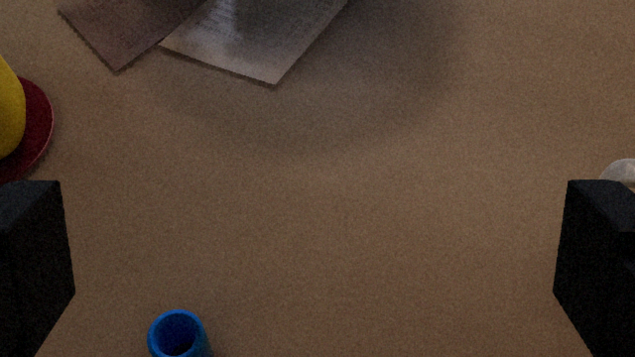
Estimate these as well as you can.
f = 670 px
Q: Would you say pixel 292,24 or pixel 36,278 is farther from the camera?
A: Pixel 292,24
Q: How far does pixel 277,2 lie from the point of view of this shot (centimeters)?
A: Around 46.7cm
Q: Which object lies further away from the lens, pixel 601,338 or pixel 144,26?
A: Pixel 144,26
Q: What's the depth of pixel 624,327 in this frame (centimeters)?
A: Around 7.8cm
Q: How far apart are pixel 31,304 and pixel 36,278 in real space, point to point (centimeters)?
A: Around 0.3cm
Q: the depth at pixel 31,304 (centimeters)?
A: Around 8.5cm
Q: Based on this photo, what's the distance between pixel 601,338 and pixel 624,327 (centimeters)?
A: Around 0.6cm
